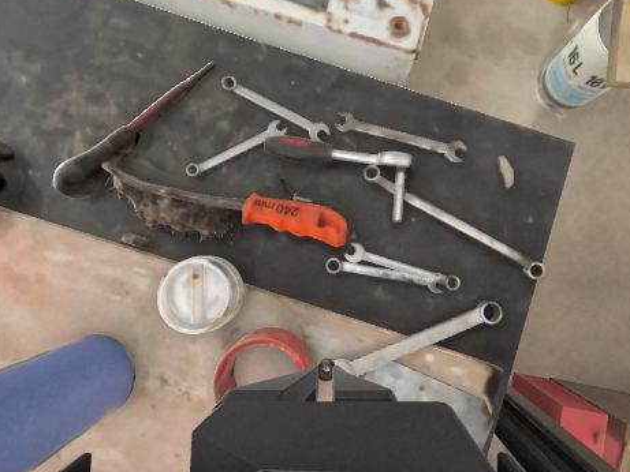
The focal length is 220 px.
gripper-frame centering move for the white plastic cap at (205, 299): Left 0.112 m; up 0.034 m
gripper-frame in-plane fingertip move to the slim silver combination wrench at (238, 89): Left 0.097 m; up 0.242 m
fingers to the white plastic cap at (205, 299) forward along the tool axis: 0.058 m
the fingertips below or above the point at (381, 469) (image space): Above
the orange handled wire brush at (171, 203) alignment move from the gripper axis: Left 0.149 m; up 0.121 m
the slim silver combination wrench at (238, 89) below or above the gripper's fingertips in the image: Above
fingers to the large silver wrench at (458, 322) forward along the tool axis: 0.073 m
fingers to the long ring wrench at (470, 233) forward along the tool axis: 0.080 m
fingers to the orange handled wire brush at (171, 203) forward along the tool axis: 0.064 m
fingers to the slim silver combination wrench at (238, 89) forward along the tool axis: 0.081 m
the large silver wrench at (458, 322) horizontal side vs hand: Right
